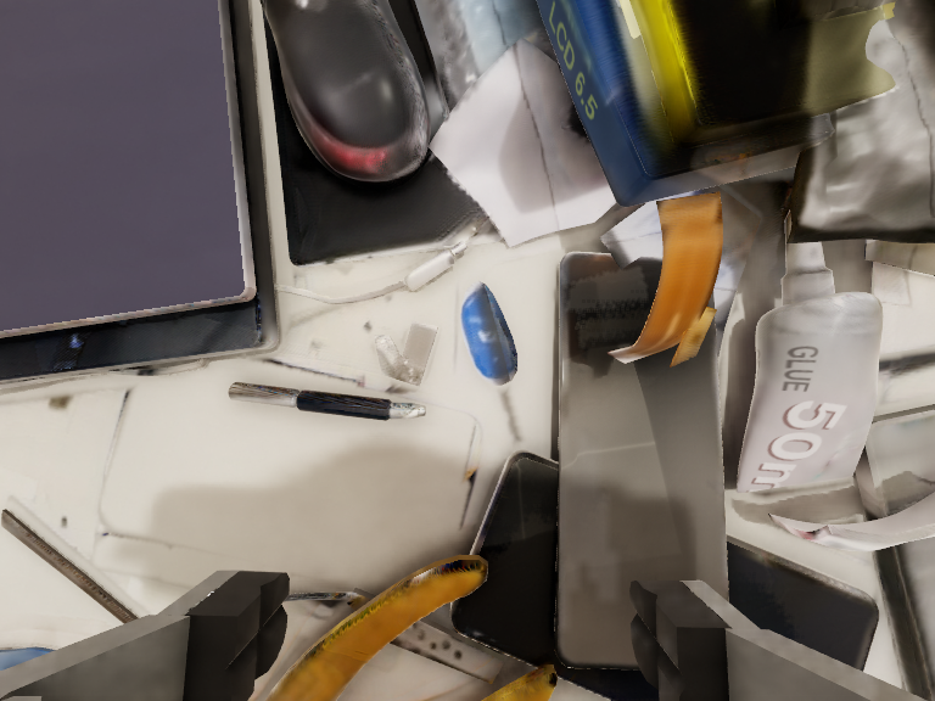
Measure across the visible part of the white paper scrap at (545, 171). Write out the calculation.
Actual size ~ 7.3 cm
Endpoints: (474, 82), (587, 223)
Apparent size = sqrt((587 - 474)**2 + (223 - 82)**2) = 181 px
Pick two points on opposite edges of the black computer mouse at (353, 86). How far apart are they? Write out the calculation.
Actual size ~ 5.1 cm
Endpoints: (288, 105), (417, 69)
Apparent size = sqrt((417 - 288)**2 + (105 - 69)**2) = 134 px
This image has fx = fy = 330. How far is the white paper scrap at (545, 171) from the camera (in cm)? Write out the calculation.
Depth = focal length * actual size / apparent size = 330 * 7.3 / 181 = 13.3 cm
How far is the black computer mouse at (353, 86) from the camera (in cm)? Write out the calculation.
Depth = focal length * actual size / apparent size = 330 * 5.1 / 134 = 12.6 cm
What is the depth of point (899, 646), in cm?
13.6
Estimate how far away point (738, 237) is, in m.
0.145
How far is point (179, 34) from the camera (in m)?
0.128
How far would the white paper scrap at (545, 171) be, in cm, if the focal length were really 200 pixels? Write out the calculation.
Depth = focal length * actual size / apparent size = 200 * 7.3 / 181 = 8.1 cm
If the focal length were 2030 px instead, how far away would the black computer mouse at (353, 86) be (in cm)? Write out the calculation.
Depth = focal length * actual size / apparent size = 2030 * 5.1 / 134 = 77.3 cm
